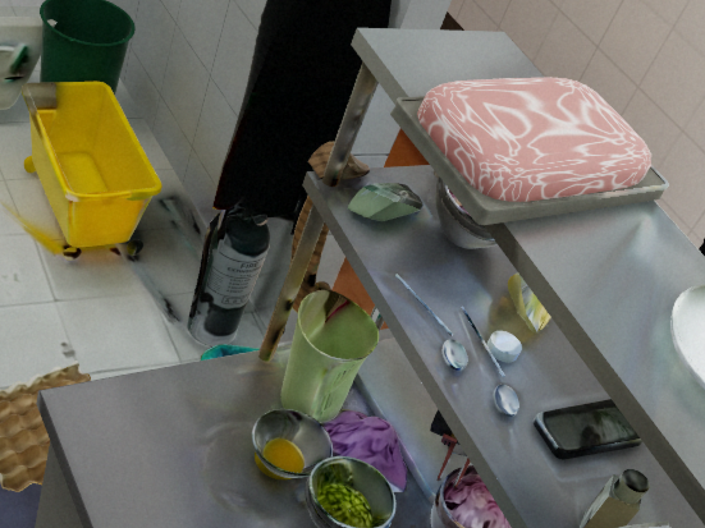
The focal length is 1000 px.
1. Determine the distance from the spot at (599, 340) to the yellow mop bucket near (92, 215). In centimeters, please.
~218 cm
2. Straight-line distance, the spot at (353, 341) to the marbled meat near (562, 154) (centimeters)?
~74 cm
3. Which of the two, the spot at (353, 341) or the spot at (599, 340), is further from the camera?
The spot at (353, 341)
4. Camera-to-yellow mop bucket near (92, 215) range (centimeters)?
~306 cm
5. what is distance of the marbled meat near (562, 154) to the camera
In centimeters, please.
~131 cm
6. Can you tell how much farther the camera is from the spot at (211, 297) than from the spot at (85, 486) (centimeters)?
~130 cm
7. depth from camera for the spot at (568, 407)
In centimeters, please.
~146 cm
